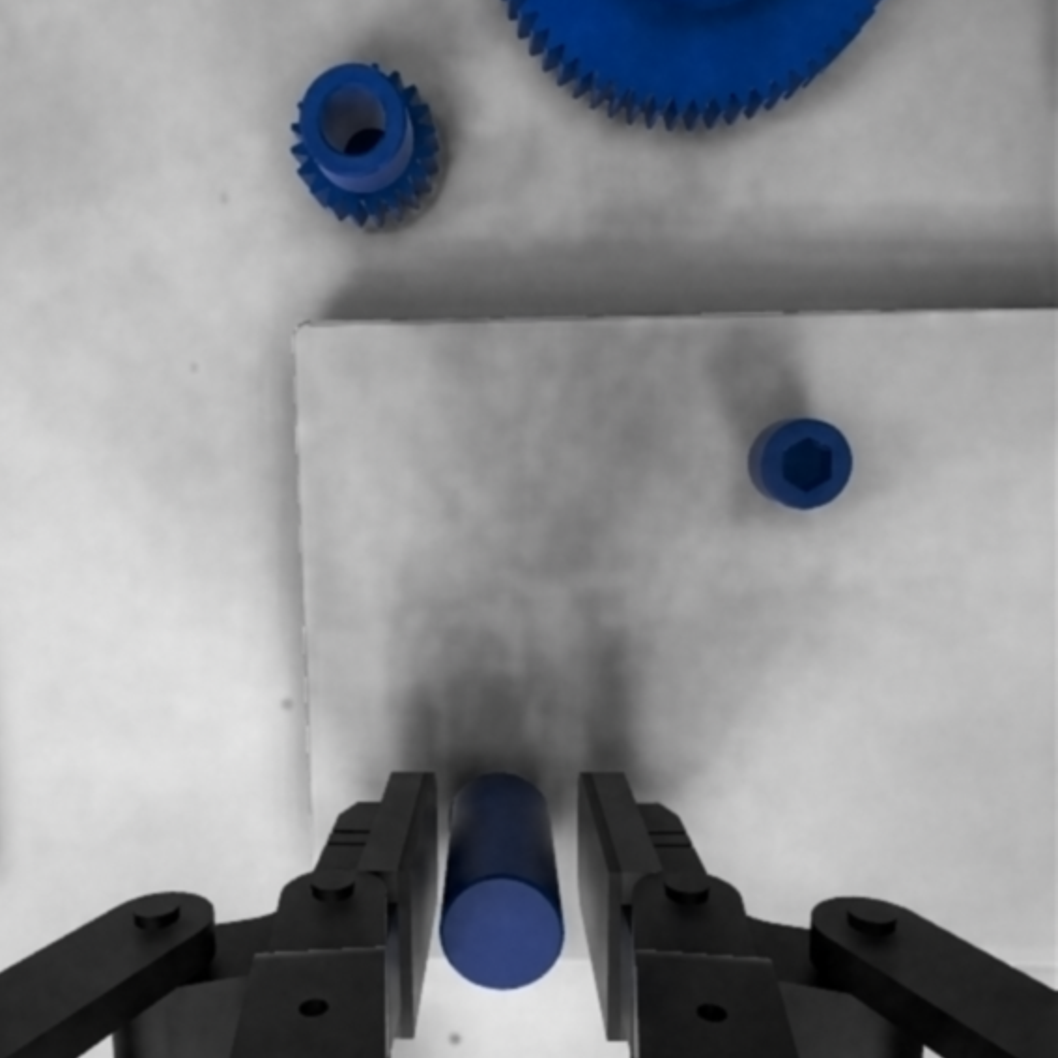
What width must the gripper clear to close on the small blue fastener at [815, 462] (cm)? 1.4 centimeters.
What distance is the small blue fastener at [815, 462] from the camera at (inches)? 5.6 inches.
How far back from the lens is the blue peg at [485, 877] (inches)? 5.0 inches.
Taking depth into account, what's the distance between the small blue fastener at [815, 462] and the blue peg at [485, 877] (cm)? 7.5 centimeters.
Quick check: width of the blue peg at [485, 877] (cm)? 1.5 centimeters.
